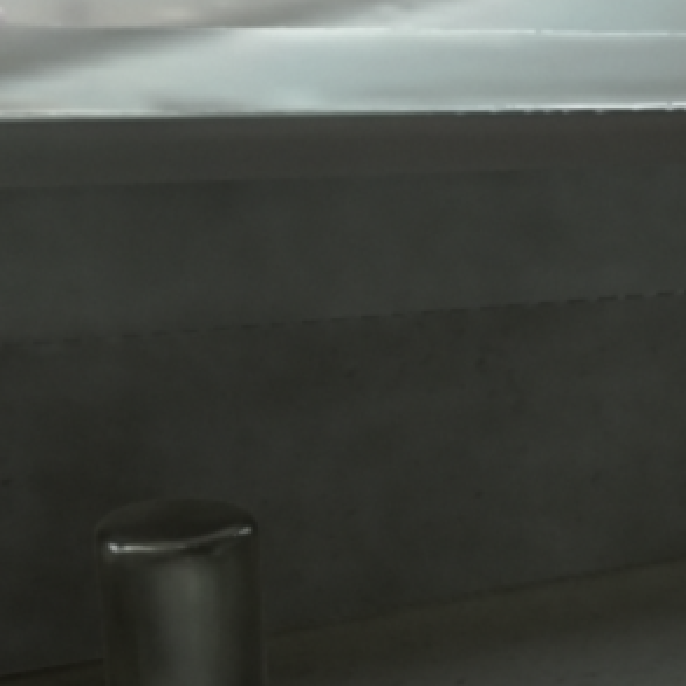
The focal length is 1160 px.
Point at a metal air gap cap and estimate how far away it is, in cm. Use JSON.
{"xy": [186, 565], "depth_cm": 27.9}
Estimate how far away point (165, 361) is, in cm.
35.5
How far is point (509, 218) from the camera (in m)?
0.386
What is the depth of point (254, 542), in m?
0.292
